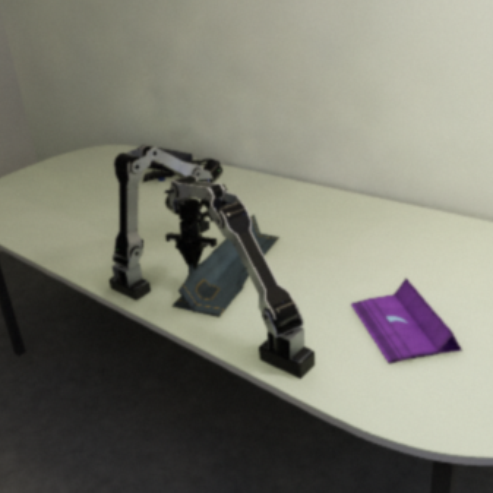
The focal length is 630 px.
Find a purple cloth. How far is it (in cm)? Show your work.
Position in the image: (400, 329)
Opposite edges: (377, 345), (432, 310)
Size in pixels = √((432 - 377)² + (345 - 310)²) = 65 px
True size ≈ 16.8 cm
Distance = focal length · true size / size in pixels = 630 · 16.8 / 65 = 162.8 cm
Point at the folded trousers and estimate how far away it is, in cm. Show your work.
Position in the image: (201, 290)
Opposite edges: (188, 267), (241, 290)
Size in pixels = √((241 - 188)² + (290 - 267)²) = 58 px
True size ≈ 17.3 cm
Distance = focal length · true size / size in pixels = 630 · 17.3 / 58 = 187.9 cm
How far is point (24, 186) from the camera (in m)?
2.854
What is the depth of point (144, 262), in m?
2.096
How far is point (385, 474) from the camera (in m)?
2.120
